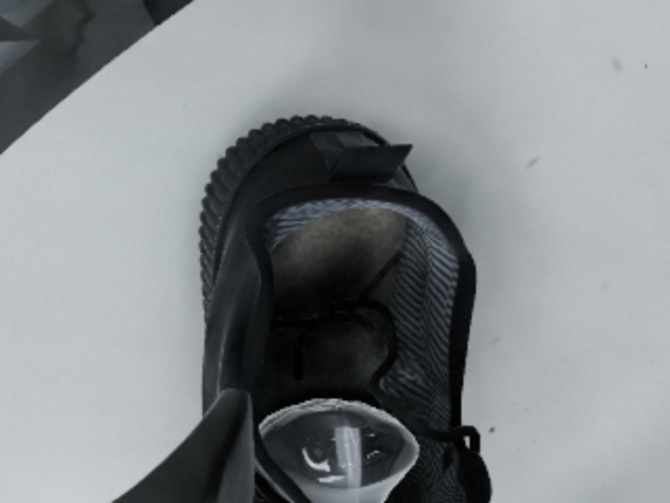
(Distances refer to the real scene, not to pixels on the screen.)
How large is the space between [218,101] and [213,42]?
0.025 m

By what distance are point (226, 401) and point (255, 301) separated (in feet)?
0.222

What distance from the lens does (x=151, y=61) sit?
233 millimetres

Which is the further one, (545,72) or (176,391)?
(545,72)

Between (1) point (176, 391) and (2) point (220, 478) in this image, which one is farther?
(1) point (176, 391)

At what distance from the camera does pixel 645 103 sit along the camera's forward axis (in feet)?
0.946

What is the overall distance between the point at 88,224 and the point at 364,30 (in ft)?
0.459

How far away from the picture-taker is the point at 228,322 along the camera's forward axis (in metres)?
0.186

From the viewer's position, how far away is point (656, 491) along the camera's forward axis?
32.1 centimetres

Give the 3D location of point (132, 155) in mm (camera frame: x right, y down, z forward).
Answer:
(-80, -40, 235)

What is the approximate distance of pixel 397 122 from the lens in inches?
10.19

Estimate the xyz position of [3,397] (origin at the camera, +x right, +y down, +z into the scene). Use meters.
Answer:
(-0.142, 0.060, 0.231)

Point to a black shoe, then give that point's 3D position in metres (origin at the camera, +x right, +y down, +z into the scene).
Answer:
(380, 261), at (0.017, 0.004, 0.228)

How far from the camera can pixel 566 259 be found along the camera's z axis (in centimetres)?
28.5

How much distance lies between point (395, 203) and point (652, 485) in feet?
0.934

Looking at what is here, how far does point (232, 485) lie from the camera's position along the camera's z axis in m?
0.088

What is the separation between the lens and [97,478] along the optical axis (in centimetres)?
24.4
